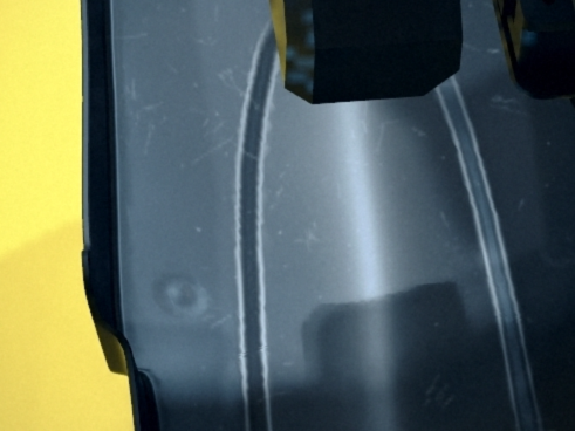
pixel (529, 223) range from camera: 80 cm.
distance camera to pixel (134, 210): 81 cm.
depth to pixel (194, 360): 79 cm.
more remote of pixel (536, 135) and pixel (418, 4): Pixel (536, 135).
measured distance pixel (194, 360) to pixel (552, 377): 9 cm.
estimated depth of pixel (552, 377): 78 cm.
